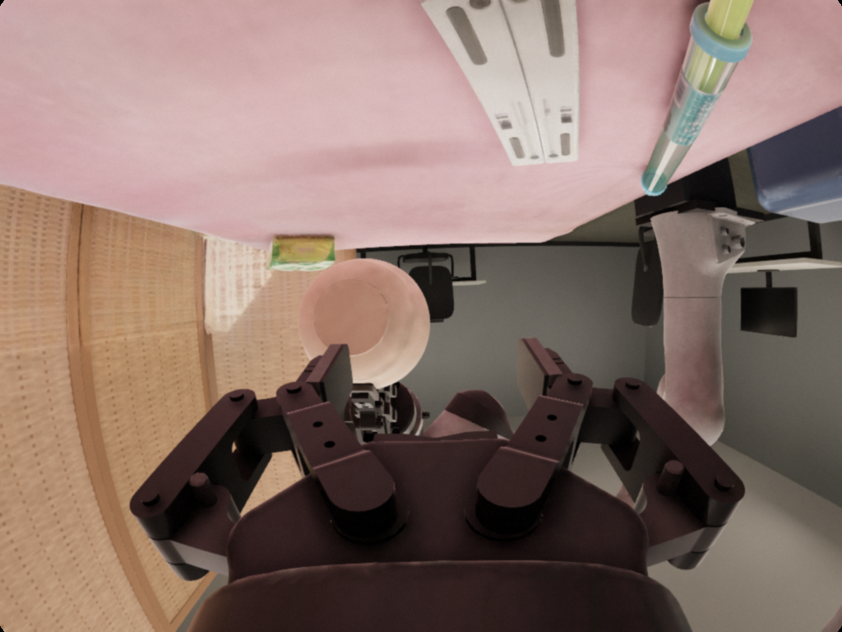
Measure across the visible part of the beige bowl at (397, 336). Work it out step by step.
True size ≈ 10.6 cm
Edge pixels: (307, 288), (424, 351)
Apparent size = √((424 - 307)² + (351 - 288)²) = 133 px
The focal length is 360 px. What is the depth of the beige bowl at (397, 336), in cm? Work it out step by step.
Depth = focal length · true size / apparent size = 360 · 10.6 / 133 = 28.7 cm
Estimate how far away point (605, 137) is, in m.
0.26
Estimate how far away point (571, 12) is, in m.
0.10
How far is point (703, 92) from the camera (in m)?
0.12
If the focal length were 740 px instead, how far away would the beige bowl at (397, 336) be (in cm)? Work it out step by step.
Depth = focal length · true size / apparent size = 740 · 10.6 / 133 = 59.0 cm
